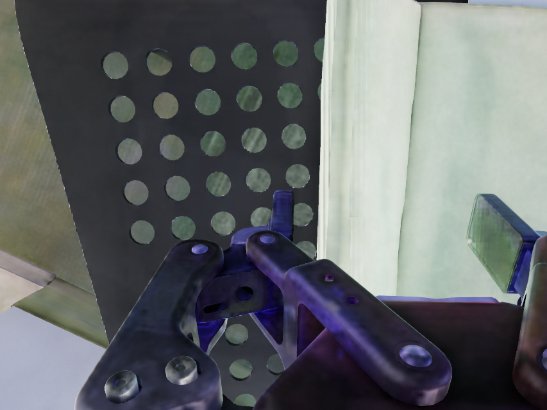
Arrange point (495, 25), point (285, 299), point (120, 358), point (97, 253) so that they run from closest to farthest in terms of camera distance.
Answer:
point (120, 358) → point (285, 299) → point (495, 25) → point (97, 253)

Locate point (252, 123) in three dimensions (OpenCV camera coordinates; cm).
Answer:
(-1.1, -4.4, 23.1)

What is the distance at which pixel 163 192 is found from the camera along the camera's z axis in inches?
9.12

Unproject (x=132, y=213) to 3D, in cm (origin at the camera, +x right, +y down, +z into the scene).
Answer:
(-7.6, 0.5, 23.2)

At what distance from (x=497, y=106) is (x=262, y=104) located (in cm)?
12.0

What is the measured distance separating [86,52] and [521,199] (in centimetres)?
23.6

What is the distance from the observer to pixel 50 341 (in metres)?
0.571

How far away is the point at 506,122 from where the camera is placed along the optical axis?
0.683 feet

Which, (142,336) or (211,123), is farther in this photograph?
(211,123)

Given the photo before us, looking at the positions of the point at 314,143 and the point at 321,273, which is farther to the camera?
the point at 314,143

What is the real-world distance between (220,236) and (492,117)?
0.156 metres

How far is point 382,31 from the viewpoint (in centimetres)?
18.3

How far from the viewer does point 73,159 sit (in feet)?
0.751

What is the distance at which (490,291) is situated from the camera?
220mm

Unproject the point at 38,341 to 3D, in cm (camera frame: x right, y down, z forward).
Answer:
(-30.7, 17.9, 56.1)

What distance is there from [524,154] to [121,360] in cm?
21.1

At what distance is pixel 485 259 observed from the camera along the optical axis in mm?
148

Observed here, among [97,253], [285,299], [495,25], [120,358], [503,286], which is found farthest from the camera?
[97,253]

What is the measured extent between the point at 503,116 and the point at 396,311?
0.161 metres

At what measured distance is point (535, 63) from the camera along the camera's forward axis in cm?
20.3

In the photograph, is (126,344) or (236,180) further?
(236,180)

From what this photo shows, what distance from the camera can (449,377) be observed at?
69 millimetres

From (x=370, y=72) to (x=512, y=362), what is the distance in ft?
0.434
